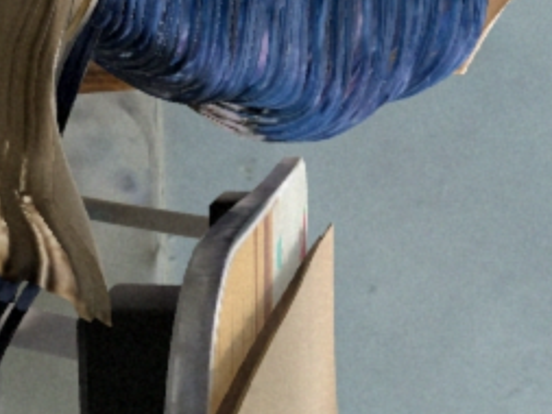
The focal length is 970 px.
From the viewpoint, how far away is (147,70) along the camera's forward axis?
45.4 cm

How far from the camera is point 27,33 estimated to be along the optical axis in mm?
276

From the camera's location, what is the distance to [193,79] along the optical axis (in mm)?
467

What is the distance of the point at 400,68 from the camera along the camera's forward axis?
507mm

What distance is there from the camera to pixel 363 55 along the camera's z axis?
19.52 inches

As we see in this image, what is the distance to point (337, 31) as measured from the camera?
478 millimetres

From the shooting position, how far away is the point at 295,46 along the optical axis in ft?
1.561

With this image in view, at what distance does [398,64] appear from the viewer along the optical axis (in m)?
0.504
